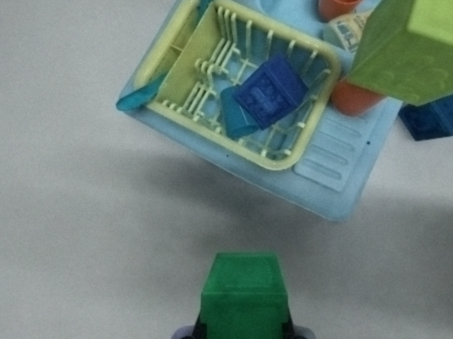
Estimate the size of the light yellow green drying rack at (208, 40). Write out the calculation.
Real size ≈ 18.1 cm
Edges: (159, 37), (319, 118)
Size in the image = √((319 − 159)² + (118 − 37)²) = 179 px
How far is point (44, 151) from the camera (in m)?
0.285
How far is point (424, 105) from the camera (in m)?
0.244
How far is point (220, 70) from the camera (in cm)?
23.0
